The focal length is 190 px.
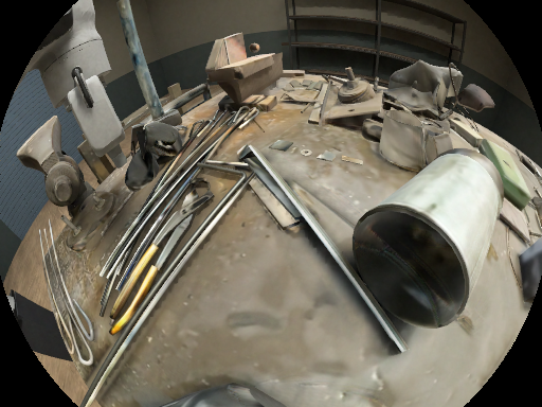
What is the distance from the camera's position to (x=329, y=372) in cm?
11.4

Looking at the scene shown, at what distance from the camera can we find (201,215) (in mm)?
240

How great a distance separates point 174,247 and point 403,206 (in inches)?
8.95

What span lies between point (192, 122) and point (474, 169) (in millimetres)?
556

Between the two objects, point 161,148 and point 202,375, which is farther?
point 161,148

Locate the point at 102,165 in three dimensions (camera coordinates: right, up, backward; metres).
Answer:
(-1.418, 0.316, -1.163)

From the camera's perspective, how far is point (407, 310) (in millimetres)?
123

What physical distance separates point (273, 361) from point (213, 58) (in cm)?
54.5

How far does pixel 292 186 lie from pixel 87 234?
1.167 ft

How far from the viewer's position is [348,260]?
18.2 cm

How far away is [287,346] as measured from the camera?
13.5cm

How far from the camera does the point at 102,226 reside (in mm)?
247

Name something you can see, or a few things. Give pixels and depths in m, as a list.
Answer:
- metal plate [356, 99]: 0.357 m
- yellow handled pliers [177, 219]: 0.225 m
- grey metal cylinder [399, 237]: 0.176 m
- open grey cylinder [398, 145]: 0.252 m

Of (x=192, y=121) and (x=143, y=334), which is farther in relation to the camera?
(x=192, y=121)

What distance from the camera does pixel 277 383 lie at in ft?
0.369

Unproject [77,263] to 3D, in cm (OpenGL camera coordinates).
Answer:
(-32.8, -10.2, -19.8)

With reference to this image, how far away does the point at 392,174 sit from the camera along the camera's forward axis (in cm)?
25.5

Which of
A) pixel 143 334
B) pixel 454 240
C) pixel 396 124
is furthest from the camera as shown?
pixel 396 124
